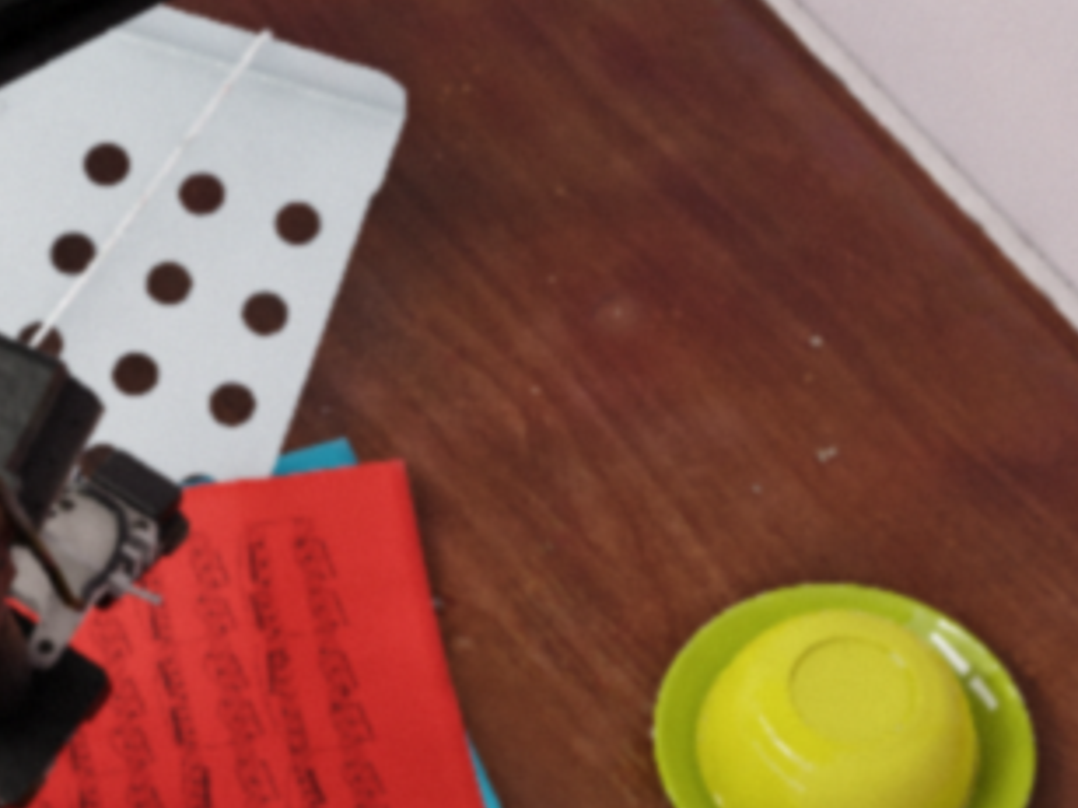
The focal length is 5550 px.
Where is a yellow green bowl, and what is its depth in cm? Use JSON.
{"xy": [789, 753], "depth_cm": 223.1}
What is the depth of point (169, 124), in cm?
238.1
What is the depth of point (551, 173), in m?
2.457
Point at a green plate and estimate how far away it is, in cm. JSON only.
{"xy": [988, 704], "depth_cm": 229.2}
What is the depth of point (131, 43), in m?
2.393
